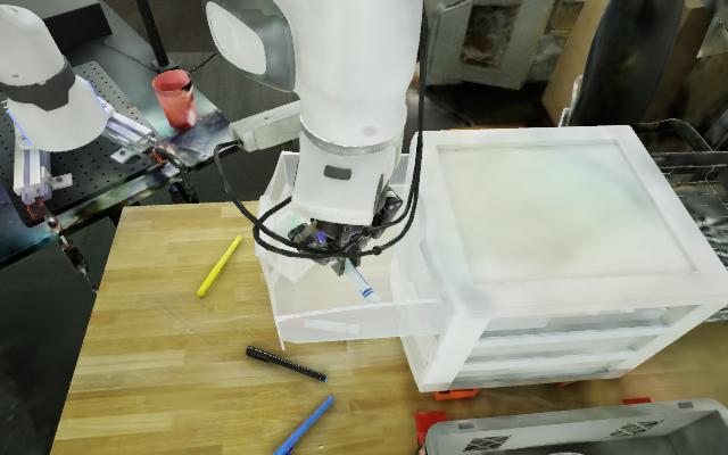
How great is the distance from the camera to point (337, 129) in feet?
1.096

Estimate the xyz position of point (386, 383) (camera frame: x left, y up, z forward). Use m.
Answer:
(-0.035, -0.245, 0.696)

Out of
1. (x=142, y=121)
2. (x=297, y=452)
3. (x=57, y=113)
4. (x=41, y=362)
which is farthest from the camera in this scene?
(x=41, y=362)

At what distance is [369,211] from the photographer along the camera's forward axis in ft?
1.099

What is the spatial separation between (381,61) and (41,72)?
0.762 m

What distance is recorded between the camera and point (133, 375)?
68.7cm

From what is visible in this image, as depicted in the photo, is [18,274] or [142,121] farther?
[18,274]

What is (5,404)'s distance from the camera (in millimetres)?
1361

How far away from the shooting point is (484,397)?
0.690 metres

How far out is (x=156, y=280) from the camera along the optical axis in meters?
0.789

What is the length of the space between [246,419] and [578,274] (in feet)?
1.635

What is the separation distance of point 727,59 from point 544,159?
4.252 ft

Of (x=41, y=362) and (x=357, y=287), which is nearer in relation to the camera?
(x=357, y=287)

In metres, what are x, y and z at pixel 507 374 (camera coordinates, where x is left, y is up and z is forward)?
(-0.206, -0.211, 0.636)

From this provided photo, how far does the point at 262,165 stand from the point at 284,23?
1.782m

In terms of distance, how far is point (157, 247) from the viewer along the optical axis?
2.728 ft

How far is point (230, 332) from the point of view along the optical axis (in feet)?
2.415
